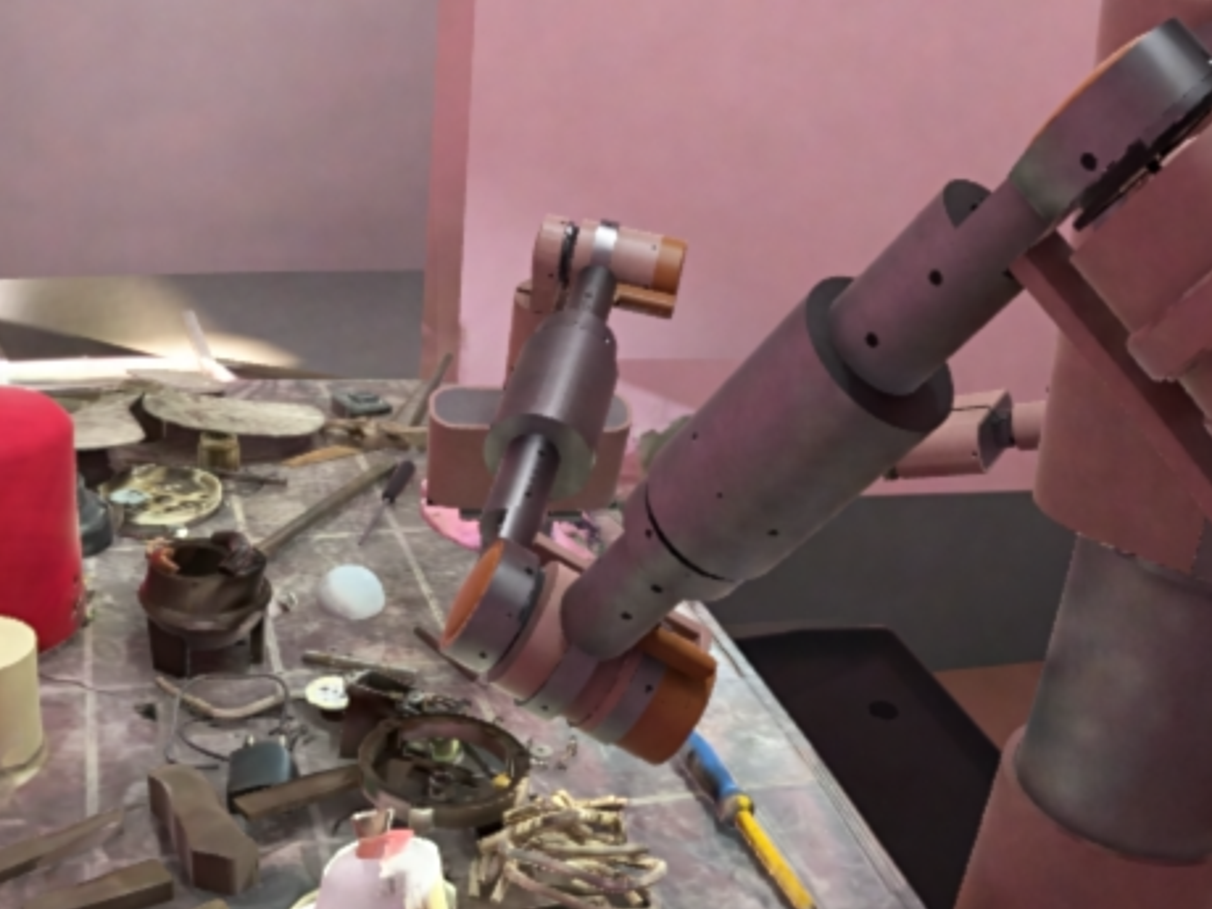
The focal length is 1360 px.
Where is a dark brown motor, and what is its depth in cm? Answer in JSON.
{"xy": [209, 612], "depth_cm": 100.4}
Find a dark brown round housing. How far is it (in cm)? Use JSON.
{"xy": [385, 783], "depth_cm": 83.8}
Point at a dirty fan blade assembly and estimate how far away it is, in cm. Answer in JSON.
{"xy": [125, 422], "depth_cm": 136.2}
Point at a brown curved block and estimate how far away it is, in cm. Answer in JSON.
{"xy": [198, 841], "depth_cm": 79.7}
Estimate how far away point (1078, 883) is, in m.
0.749
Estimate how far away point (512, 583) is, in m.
0.619
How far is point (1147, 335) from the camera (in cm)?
34.6
